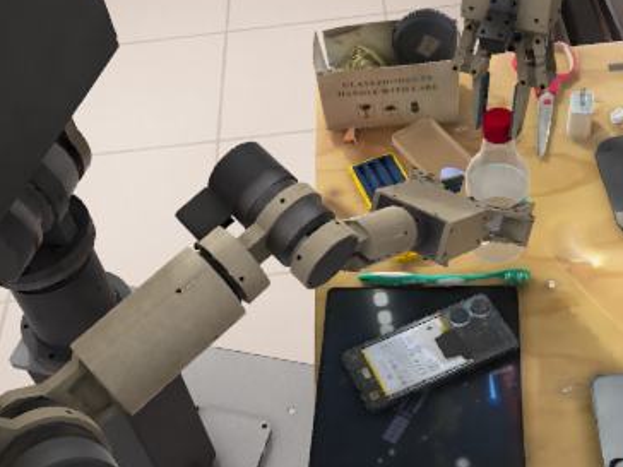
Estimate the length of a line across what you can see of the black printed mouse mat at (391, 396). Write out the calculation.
Real size ≈ 21.3 cm
Endpoints: (314, 396), (522, 396)
Size in the image = 522 − 314 = 208 px
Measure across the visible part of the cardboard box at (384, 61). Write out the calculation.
Real size ≈ 14.2 cm
Endpoints: (382, 20), (389, 126)
Size in the image = √((389 − 382)² + (126 − 20)²) = 106 px
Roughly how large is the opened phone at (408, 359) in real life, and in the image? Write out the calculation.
Real size ≈ 17.5 cm
Endpoints: (354, 384), (503, 318)
Size in the image = √((503 − 354)² + (384 − 318)²) = 163 px
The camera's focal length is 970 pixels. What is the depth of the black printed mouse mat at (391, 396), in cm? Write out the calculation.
Depth = focal length × real size ÷ size in the image = 970 × 21.3 ÷ 208 = 99.3 cm
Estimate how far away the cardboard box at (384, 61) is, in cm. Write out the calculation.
Depth = focal length × real size ÷ size in the image = 970 × 14.2 ÷ 106 = 129.9 cm
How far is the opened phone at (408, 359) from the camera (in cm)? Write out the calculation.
Depth = focal length × real size ÷ size in the image = 970 × 17.5 ÷ 163 = 104.1 cm
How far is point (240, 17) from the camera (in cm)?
275.8
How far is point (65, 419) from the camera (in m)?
0.640
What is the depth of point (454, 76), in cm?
121.6
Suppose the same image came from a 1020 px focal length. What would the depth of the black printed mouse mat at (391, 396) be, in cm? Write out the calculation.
Depth = focal length × real size ÷ size in the image = 1020 × 21.3 ÷ 208 = 104.5 cm
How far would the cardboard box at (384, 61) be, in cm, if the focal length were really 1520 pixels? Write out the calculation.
Depth = focal length × real size ÷ size in the image = 1520 × 14.2 ÷ 106 = 203.6 cm
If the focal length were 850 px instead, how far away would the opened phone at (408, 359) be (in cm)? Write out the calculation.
Depth = focal length × real size ÷ size in the image = 850 × 17.5 ÷ 163 = 91.3 cm
